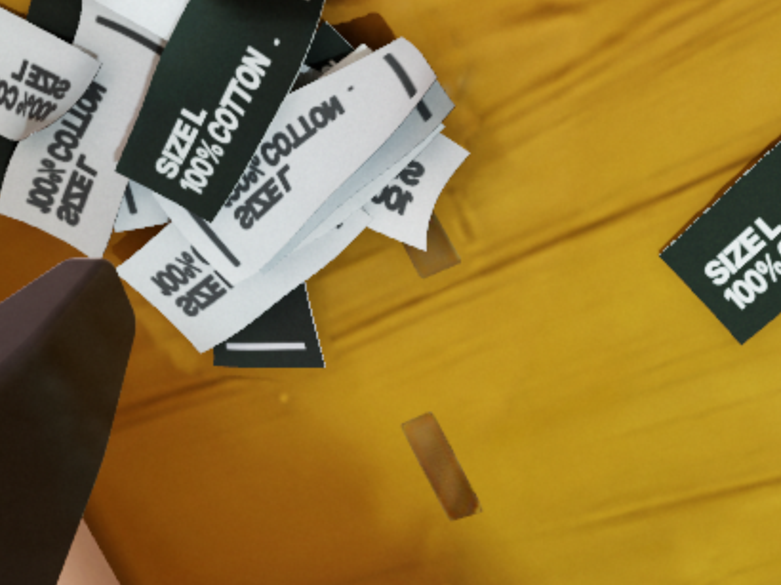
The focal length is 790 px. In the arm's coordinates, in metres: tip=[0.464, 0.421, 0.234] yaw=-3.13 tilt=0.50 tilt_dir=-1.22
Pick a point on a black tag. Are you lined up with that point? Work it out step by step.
Black tag: pixel (738, 242)
Going straight down, the gripper lands at: (608, 136)
Gap right in the picture ≈ 0.042 m
Gap up in the picture ≈ -0.033 m
Picture right, in the arm's axes = (cos(yaw), sin(yaw)) = (cos(-3.13), sin(-3.13)) = (-1.000, -0.012)
Picture up, in the arm's axes = (-sin(yaw), cos(yaw)) = (0.012, -1.000)
Move = gap right · picture right + gap up · picture up = 0.042 · (-1.000, -0.012) + (-0.033) · (0.012, -1.000) = (-0.042, 0.032) m
Goal = tip + move = (0.464, 0.421) + (-0.042, 0.032) = (0.422, 0.453) m
Distance to move = √((-0.042)² + 0.032²) = 0.053 m
Lined up (within 0.02 m)? 0.053 ≥ 0.02, so no
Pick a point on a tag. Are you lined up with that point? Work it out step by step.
Tag: pixel (18, 84)
Going straight down, the gripper lands at: (608, 136)
Gap right in the picture ≈ -0.209 m
Gap up in the picture ≈ 0.015 m
Picture right, in the arm's axes = (cos(yaw), sin(yaw)) = (cos(-3.13), sin(-3.13)) = (-1.000, -0.012)
Picture up, in the arm's axes = (-sin(yaw), cos(yaw)) = (0.012, -1.000)
Move = gap right · picture right + gap up · picture up = -0.209 · (-1.000, -0.012) + 0.015 · (0.012, -1.000) = (0.209, -0.012) m
Goal = tip + move = (0.464, 0.421) + (0.209, -0.012) = (0.673, 0.409) m
Distance to move = √(0.209² + (-0.012)²) = 0.209 m
Lined up (within 0.02 m)? 0.209 ≥ 0.02, so no
